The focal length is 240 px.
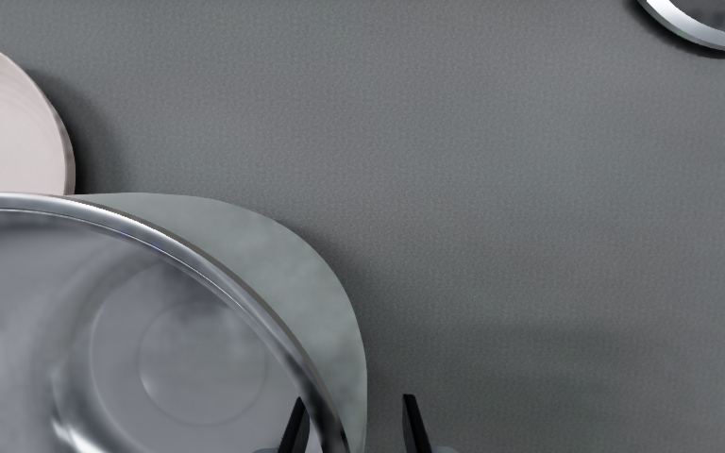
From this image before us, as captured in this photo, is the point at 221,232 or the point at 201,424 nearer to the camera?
the point at 221,232

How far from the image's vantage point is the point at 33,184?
208 millimetres

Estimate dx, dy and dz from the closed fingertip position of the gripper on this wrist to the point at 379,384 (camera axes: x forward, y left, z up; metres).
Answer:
(0.095, -0.019, -0.049)

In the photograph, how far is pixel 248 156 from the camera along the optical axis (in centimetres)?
21.4

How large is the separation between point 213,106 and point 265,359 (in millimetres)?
218

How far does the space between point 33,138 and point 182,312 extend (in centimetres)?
20.5

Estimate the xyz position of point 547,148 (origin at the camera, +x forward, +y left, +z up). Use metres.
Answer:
(0.215, -0.166, 0.070)

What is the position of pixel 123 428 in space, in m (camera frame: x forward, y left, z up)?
(0.187, 0.187, -0.158)

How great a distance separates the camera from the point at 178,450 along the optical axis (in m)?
0.189

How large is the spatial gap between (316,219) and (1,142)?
0.910ft

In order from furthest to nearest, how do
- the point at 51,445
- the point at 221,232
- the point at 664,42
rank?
the point at 664,42 → the point at 51,445 → the point at 221,232

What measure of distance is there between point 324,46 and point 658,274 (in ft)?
1.203

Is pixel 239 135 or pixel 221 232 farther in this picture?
pixel 239 135

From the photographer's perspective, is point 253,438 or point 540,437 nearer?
point 253,438

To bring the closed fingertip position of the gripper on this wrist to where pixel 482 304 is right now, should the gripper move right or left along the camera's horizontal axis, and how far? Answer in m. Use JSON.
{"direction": "right", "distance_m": 0.115}

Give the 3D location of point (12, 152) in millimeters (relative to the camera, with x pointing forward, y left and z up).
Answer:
(207, 302, 64)

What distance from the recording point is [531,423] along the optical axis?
0.746ft

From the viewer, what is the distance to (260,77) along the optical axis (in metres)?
0.211

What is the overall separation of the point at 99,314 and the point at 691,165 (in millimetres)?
512

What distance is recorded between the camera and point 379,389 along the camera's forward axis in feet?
0.739

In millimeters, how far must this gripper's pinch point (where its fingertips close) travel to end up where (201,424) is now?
147

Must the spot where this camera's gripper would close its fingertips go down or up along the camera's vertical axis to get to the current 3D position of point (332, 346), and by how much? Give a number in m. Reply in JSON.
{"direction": "up", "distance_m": 0.044}

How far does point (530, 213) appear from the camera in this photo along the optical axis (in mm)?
218

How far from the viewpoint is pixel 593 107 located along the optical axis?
0.213 metres

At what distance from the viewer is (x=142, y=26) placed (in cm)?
20.9

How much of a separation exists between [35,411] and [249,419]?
0.143 metres

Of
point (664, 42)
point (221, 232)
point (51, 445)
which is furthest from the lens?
point (664, 42)
